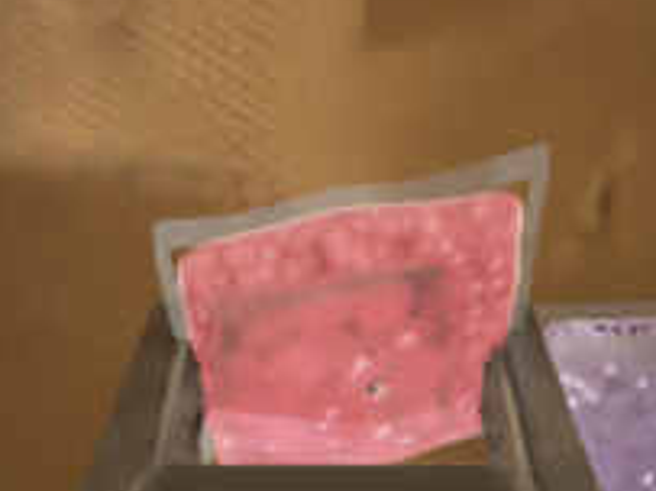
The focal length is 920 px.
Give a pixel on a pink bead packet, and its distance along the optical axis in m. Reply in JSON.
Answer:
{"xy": [424, 285], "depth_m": 0.112}

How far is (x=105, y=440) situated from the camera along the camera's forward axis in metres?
0.108

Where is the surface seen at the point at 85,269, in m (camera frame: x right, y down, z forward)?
(-0.060, 0.006, 0.232)

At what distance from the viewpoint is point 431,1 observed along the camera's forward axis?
9.02 inches

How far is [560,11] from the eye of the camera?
0.227m

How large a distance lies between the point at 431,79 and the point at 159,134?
0.225 feet

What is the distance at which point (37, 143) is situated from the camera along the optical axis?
0.234 meters

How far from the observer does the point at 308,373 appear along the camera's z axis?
0.396 ft

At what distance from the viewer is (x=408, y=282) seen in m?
0.111

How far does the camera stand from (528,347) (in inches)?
4.75

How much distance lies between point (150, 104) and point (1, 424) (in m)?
0.088

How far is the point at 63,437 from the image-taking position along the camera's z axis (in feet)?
0.758

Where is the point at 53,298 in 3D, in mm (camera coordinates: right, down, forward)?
(-69, 14, 232)
